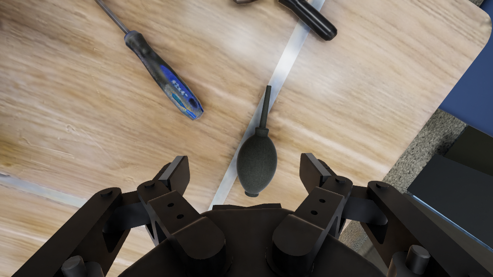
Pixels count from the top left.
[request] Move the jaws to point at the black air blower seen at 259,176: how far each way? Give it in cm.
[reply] 2 centimetres right and 5 centimetres down
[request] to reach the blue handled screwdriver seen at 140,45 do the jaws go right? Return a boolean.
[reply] false
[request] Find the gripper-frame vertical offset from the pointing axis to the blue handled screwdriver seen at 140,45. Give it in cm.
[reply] 10 centimetres up
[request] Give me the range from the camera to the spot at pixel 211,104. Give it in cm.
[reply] 26 centimetres
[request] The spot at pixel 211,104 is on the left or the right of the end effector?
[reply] left
